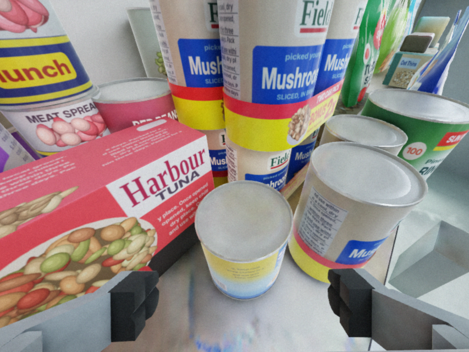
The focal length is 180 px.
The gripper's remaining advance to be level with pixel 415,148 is 4.4 inches.
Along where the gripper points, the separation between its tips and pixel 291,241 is 3.9 inches.
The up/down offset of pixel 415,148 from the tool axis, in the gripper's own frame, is 3.1 inches up.
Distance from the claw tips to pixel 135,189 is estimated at 3.5 inches.
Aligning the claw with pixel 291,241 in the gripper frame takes 1.8 inches right and 0.7 inches down.
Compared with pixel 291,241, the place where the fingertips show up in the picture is lower.
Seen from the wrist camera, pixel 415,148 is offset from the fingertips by 7.2 inches right.
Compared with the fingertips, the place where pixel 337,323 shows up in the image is lower.
